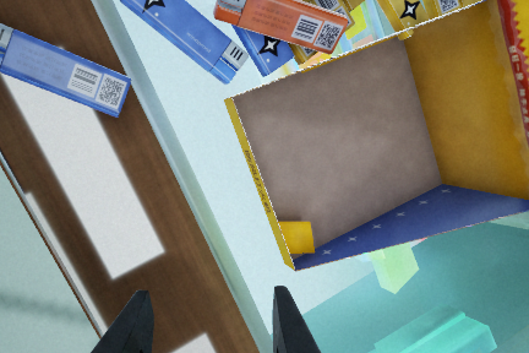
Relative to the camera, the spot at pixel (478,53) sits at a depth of 0.281 m.
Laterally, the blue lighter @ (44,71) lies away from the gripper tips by 0.102 m to the left.
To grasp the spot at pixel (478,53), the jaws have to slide right.
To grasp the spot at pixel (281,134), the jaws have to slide right.
